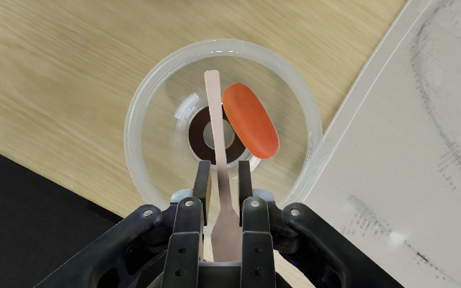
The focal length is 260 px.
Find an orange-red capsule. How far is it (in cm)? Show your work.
Position in the image: (253, 128)
Opposite edges: (229, 85), (272, 156)
Size in the image = √((272 - 229)² + (156 - 85)²) = 83 px
Physical size ≈ 8.5 cm
Distance = focal length × physical size / size in the image = 260 × 8.5 / 83 = 26.6 cm
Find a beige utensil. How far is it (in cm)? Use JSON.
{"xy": [227, 230], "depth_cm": 16.5}
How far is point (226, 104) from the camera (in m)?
0.262
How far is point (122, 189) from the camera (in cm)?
29.7
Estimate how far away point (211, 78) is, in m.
0.196
